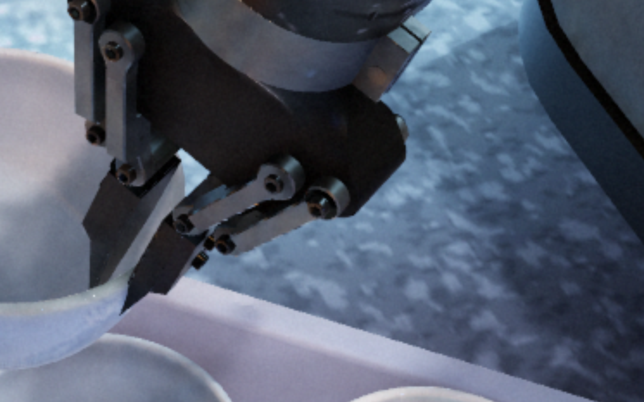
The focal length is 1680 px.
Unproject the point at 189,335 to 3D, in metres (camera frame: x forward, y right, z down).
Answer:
(0.684, -0.054, 0.055)

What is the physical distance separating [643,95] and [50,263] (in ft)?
1.26

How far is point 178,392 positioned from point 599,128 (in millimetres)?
299

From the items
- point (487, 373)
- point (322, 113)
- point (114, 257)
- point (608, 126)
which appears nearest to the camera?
point (322, 113)

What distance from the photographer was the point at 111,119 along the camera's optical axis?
435 mm

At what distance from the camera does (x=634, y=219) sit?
857 mm

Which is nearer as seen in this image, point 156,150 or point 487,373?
point 156,150

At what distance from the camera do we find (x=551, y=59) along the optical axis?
0.90 m

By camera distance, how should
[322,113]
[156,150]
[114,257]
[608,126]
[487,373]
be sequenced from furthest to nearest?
[608,126] > [487,373] > [114,257] > [156,150] > [322,113]

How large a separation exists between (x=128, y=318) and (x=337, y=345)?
0.09m

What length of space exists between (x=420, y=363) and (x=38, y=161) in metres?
0.19

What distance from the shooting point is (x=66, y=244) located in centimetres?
55.2

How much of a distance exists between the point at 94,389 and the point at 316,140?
1.004ft

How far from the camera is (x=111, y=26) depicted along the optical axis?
419 mm

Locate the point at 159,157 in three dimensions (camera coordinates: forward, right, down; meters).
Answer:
(0.457, -0.044, -0.012)

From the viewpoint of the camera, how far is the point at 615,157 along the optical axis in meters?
0.86

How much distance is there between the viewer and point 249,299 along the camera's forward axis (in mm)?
684

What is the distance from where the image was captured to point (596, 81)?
0.87 metres

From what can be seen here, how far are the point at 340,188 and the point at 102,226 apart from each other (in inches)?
3.66

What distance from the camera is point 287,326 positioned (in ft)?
2.22

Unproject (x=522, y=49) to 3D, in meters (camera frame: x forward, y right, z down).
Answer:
(0.946, 0.112, -0.085)

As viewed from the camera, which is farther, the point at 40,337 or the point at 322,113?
the point at 40,337

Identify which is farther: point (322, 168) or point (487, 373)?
point (487, 373)
